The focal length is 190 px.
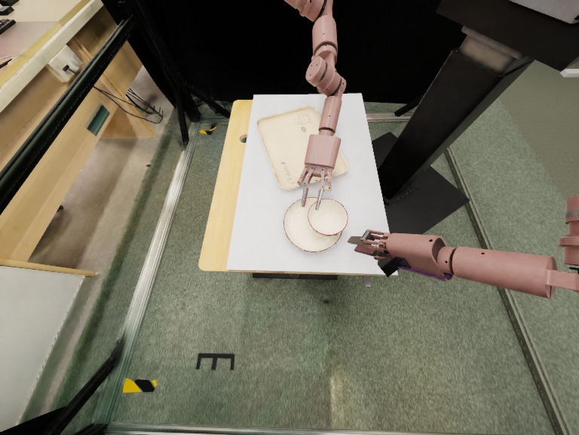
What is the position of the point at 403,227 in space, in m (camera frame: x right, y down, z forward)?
(0.542, 0.048, 0.895)

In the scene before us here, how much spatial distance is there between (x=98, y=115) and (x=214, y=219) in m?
1.29

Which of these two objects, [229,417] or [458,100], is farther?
[229,417]

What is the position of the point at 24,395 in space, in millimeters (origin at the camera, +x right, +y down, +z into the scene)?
(-1209, 810, 861)

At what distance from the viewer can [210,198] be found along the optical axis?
1.38m

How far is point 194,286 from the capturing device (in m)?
1.13

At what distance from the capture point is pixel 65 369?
3.230ft

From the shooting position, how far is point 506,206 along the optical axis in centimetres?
129.2

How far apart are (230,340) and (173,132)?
1707mm

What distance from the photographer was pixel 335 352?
0.98 meters

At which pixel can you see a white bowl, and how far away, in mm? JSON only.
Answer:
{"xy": [323, 221], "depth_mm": 593}

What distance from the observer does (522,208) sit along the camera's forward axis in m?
1.28

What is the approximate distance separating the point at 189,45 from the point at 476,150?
91.65 inches

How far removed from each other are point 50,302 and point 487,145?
9.913ft

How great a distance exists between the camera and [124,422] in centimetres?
88.4

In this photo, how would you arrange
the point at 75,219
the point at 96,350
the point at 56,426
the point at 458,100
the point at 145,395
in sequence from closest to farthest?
the point at 458,100
the point at 56,426
the point at 145,395
the point at 96,350
the point at 75,219

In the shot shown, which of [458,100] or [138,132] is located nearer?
[458,100]

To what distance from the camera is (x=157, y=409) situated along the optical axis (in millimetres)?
906
